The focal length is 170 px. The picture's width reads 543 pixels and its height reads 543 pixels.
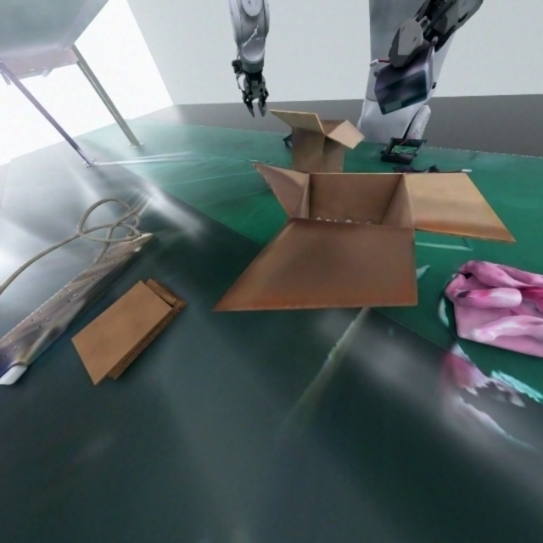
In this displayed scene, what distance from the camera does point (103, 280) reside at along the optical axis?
15.46 inches

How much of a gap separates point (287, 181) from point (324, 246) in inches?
5.69

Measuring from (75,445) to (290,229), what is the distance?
16.75 inches

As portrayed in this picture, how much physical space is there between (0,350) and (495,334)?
2.589ft

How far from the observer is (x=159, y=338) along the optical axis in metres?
0.313

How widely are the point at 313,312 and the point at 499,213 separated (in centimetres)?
46.0

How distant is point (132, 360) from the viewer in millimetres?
289

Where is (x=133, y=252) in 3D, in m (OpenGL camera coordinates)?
(-0.356, 0.049, -0.437)

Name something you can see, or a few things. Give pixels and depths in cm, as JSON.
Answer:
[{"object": "power strip", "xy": [36, 338], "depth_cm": 32.3}, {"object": "pink cloth", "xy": [495, 309], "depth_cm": 22.9}, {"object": "open cardboard box", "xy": [278, 279], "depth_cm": 17.4}]

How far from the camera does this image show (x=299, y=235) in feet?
0.695

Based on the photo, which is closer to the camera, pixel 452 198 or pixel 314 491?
pixel 314 491

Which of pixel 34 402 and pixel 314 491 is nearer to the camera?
pixel 314 491

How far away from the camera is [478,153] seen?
50.1cm

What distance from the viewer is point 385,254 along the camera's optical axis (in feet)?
0.564

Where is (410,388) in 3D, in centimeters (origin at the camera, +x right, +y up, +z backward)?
(17.9, -15.0, -21.8)

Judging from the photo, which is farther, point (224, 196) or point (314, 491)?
point (224, 196)

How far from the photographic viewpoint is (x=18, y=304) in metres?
0.430

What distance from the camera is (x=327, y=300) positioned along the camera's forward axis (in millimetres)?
148
